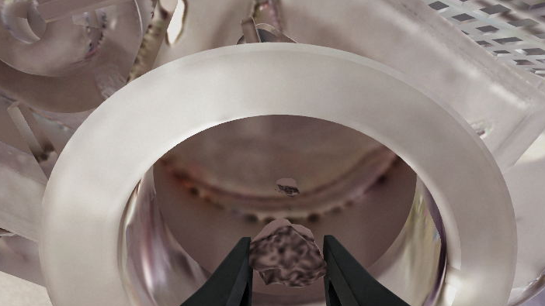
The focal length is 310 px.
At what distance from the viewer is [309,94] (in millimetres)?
90

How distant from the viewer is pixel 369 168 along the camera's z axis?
0.639 feet

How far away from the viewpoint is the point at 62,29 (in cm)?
24.1

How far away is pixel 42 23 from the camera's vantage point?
0.269 m

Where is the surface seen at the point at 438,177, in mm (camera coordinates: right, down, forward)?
(55, 8, 98)

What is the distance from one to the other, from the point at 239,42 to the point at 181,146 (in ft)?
0.279

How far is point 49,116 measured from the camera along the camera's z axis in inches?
11.77

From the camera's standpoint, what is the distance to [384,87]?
86 millimetres

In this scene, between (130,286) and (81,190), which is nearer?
(81,190)

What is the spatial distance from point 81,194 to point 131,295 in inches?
2.13

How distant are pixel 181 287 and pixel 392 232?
142 millimetres

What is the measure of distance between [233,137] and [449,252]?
0.131m

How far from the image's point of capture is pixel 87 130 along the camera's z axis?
9.1 cm

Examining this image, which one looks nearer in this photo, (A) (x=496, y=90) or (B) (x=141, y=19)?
(A) (x=496, y=90)

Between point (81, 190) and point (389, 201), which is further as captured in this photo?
point (389, 201)

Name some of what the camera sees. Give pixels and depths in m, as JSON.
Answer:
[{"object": "gas hose", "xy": [539, 285], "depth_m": 0.407}]

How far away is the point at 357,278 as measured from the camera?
0.237 ft

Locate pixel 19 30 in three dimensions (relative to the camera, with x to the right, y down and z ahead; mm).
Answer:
(-192, -93, 259)
